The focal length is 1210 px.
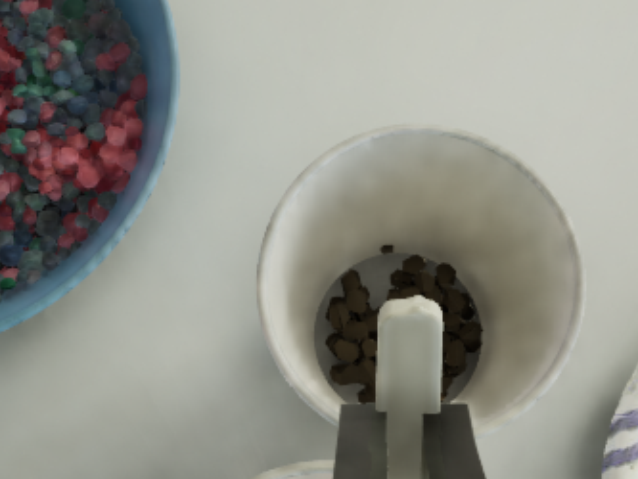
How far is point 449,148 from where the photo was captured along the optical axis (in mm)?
339

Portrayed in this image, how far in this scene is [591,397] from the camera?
1.408 ft

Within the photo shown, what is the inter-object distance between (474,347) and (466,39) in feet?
0.397

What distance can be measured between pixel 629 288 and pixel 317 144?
126 mm

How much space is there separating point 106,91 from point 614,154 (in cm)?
18.6

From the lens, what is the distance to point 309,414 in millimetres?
430

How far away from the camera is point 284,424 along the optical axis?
0.429m

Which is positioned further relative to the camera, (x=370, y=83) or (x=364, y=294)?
(x=370, y=83)

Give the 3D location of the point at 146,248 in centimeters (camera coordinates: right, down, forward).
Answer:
(-6.2, 0.3, 44.3)

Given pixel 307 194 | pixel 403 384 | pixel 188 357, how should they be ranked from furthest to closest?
pixel 188 357 > pixel 307 194 > pixel 403 384

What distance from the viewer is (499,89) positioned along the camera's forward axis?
0.454 meters

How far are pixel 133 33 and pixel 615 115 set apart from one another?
0.180m

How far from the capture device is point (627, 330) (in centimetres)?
43.4

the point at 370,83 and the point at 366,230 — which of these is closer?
the point at 366,230

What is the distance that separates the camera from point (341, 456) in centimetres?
16.2

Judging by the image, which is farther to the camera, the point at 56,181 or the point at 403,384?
the point at 56,181

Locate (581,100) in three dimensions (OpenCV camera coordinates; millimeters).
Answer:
(99, -52, 453)

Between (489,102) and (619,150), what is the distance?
0.052 m

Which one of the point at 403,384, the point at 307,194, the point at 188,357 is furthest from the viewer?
the point at 188,357

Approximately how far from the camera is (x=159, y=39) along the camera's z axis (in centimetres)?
39.6

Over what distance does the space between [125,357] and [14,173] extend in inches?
2.98

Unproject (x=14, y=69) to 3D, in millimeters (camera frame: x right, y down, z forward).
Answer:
(-104, -58, 417)

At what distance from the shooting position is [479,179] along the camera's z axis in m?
0.350
